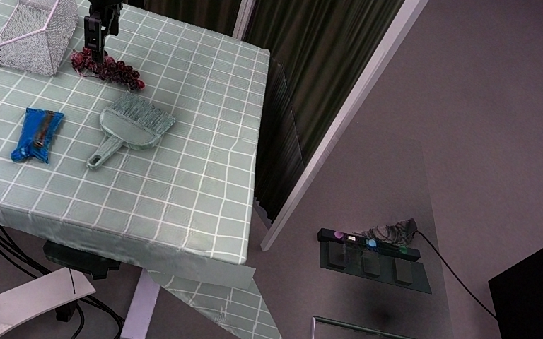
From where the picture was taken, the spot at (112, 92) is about 85 cm away.
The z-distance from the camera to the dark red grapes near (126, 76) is 85 cm.
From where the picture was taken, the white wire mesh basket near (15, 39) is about 77 cm away.
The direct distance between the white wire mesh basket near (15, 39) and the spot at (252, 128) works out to 47 cm.
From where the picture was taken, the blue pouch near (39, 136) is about 72 cm away.
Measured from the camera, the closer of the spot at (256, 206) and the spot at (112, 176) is the spot at (112, 176).
